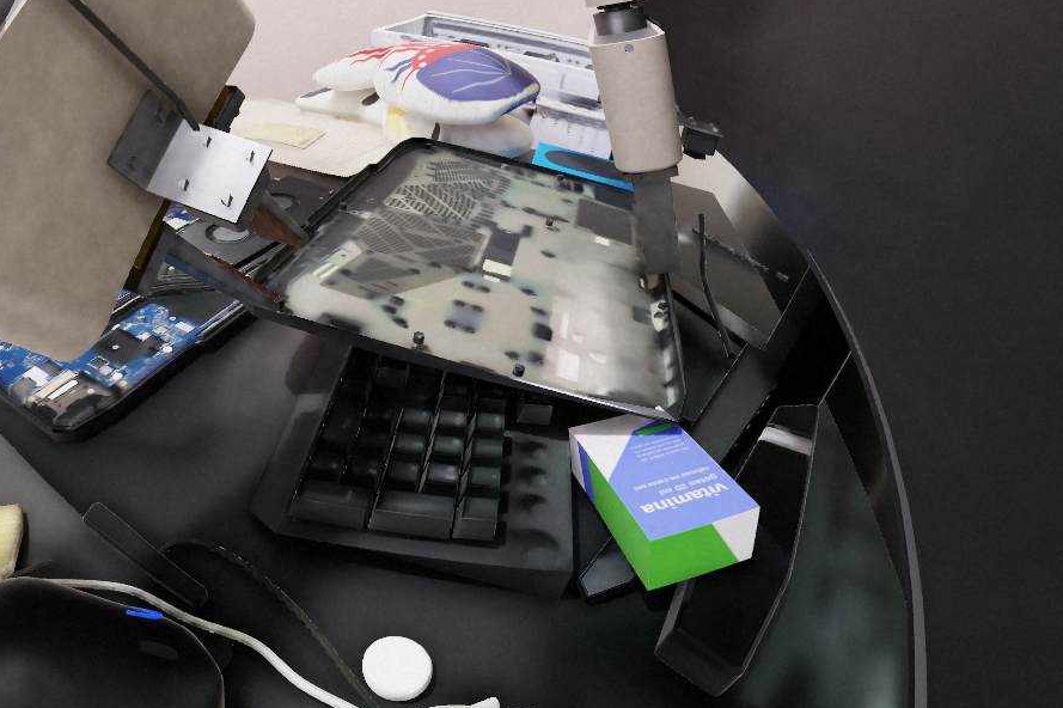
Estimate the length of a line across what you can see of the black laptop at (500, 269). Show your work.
Real span ≈ 26.4 cm
Edges: (305, 222), (675, 312)
Apparent span = sqrt((675 - 305)^2 + (312 - 222)^2) = 381 px
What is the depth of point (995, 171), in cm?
16.5
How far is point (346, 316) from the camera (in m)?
0.35
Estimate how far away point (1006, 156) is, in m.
0.16
